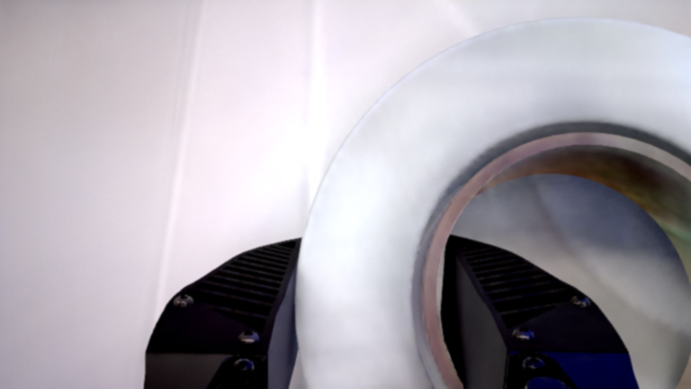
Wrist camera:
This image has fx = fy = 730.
i need the depth for the point at 490,48
=> I'd say 18.3 centimeters.
What depth would a depth sensor at the camera report for the point at 534,382?
=> The point at 534,382 sits about 12.0 centimeters away.
Could you estimate how far the white tape roll seen at 507,109 is from the camera?
=> Somewhere near 18.0 centimeters.
Does the point at 384,158 or the point at 217,336 sit farther from the camera?
=> The point at 384,158, I'd say.
From where this photo was taken, how far away is the point at 460,328?
=> Maybe 17.1 centimeters.
Work out how far the point at 217,336 is from the white tape roll seen at 507,109.
=> Estimated: 9.1 centimeters.
